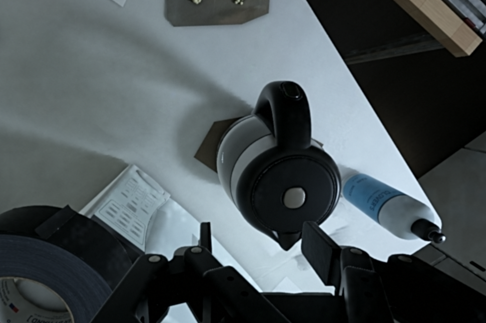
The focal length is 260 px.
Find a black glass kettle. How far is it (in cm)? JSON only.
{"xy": [263, 149], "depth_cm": 31.6}
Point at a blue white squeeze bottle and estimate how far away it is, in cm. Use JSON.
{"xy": [400, 218], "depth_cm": 38.7}
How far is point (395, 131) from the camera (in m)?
1.251
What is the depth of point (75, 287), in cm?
19.4
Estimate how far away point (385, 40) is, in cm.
111.2
